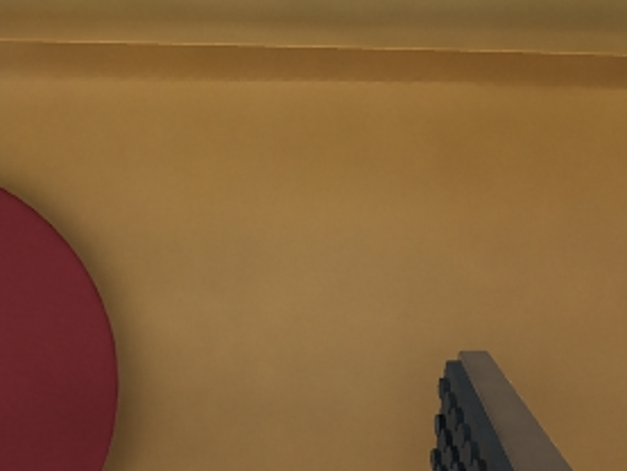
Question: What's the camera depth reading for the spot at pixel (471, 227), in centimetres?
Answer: 20.3

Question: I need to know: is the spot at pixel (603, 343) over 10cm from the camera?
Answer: yes

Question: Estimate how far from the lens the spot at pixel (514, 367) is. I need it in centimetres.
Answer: 19.9

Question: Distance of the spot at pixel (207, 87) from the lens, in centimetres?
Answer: 20.0

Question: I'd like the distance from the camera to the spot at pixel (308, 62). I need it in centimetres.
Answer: 20.4

